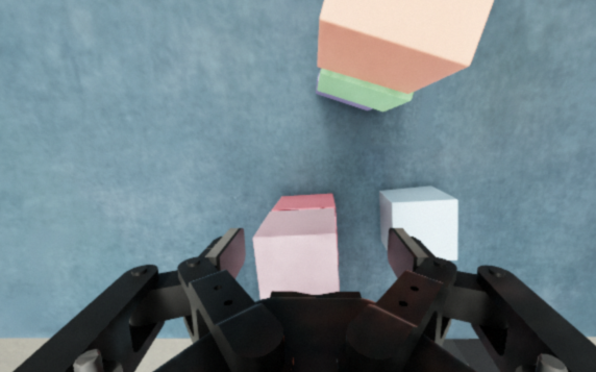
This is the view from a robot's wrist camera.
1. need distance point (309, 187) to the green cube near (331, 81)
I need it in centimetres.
It comes to 16.8cm.
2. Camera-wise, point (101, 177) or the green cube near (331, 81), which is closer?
The green cube near (331, 81) is the nearer one.
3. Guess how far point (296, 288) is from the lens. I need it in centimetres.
Close to 21.3cm.
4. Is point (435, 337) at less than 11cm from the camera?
Yes.
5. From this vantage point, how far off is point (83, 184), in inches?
The depth is 14.3in.
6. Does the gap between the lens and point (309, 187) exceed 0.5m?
No.
